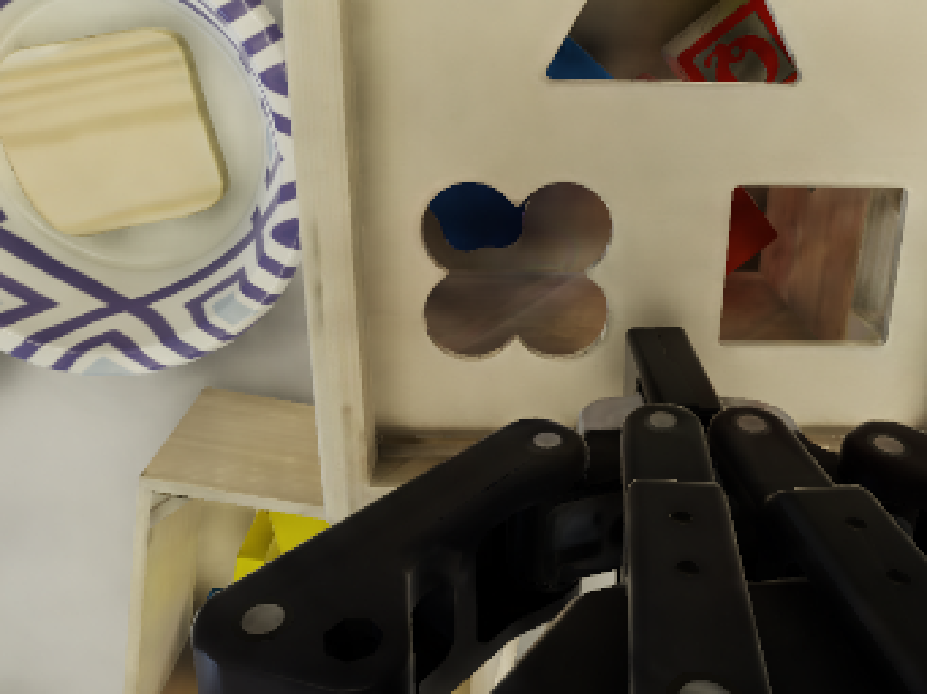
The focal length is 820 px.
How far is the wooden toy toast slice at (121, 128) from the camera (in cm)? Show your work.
Actual size ≈ 7.1 cm
Edge pixels: (5, 151), (208, 111)
Apparent size = √((208 - 5)² + (151 - 111)²) = 207 px
Distance from the camera = focal length × actual size / apparent size = 820 × 7.1 / 207 = 28.1 cm
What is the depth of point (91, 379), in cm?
31.6
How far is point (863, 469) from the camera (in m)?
0.115
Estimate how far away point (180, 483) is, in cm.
25.9
